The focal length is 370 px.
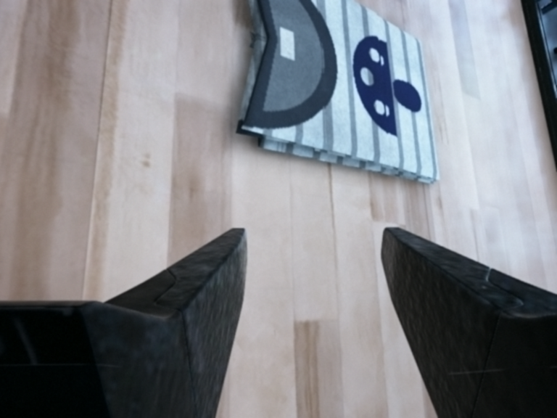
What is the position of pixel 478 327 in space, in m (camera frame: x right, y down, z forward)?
(0.034, 0.020, 0.063)

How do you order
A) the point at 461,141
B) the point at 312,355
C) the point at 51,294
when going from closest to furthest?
the point at 51,294 < the point at 312,355 < the point at 461,141

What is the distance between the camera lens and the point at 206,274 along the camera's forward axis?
72 millimetres

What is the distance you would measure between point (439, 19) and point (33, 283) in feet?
1.683

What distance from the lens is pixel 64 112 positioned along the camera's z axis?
0.689ft

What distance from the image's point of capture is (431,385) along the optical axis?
0.262 ft

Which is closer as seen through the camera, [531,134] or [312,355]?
[312,355]

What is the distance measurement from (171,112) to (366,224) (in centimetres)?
18.2

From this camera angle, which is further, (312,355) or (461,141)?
(461,141)

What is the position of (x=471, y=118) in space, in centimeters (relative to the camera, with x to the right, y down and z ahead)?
(23.9, -11.2, 45.9)

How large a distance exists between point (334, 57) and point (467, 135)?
8.97 inches

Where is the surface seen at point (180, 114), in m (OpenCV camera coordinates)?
(-0.066, -0.063, 0.248)

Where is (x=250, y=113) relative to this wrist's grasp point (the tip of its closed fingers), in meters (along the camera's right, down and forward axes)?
(-0.029, -0.076, 0.142)

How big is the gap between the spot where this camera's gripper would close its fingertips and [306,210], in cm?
17.9

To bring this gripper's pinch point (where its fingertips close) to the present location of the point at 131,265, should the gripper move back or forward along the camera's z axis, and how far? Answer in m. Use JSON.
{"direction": "forward", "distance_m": 0.101}

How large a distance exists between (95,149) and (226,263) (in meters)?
0.169

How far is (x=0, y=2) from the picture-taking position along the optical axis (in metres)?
0.204

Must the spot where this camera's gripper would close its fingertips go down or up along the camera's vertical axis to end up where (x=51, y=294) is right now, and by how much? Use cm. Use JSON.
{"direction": "down", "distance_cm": 3.2}

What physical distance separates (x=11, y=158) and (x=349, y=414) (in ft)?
0.887

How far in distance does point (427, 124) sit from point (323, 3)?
15.4 cm

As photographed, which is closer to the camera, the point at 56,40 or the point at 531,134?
the point at 56,40

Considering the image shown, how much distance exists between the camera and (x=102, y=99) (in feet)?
0.731

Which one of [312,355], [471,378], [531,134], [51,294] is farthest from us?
[531,134]

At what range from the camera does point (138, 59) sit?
240 millimetres

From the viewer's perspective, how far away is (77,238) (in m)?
0.200

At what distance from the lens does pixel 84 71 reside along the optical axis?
220mm

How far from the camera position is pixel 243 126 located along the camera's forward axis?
24.9 centimetres
